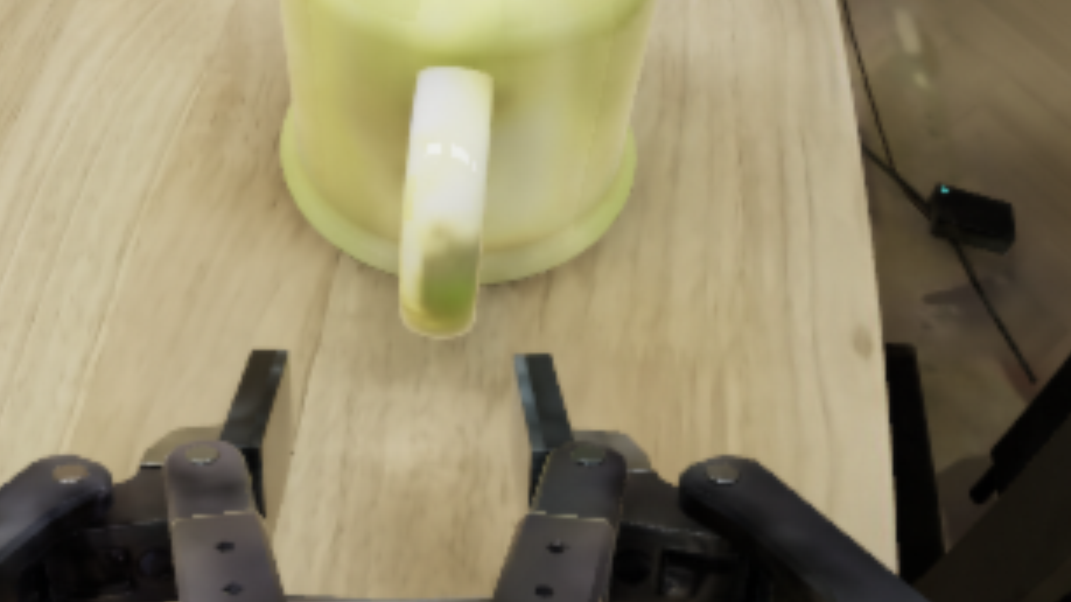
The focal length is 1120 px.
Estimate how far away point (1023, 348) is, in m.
1.048
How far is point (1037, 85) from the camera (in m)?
1.288
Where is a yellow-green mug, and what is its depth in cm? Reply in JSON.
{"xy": [425, 57], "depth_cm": 21.5}
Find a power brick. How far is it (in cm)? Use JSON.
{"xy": [995, 218], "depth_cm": 111.4}
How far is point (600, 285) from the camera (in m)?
0.272
